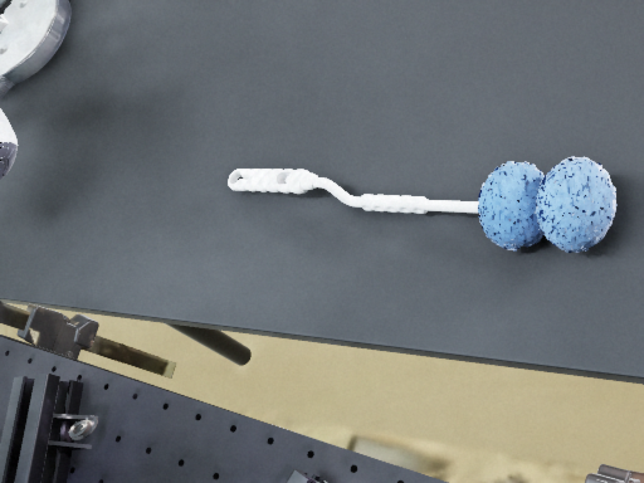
Operator: Give me the depth of pixel [149, 93]. Use centimetres.
Robot: 81.3 cm
Operator: How much farther away does pixel [112, 120] sit than pixel [138, 448], in centimetres?
Robot: 31.4 cm
Operator: Can you tell how far pixel [406, 55] is from the camera, in centimetres?
Robot: 67.0 cm
Operator: is pixel [172, 67] more distant from the lens than pixel [595, 82]
(Y/N)
Robot: Y
Operator: Estimate how far from the lens pixel [171, 152] is. Use centimetres.
Robot: 76.0 cm
Operator: Pixel [112, 120] to pixel [406, 55], how far, in centimetres?
Robot: 34.3 cm
Operator: From pixel [171, 152], how far is pixel [595, 82], in centimetres?
Robot: 40.6 cm
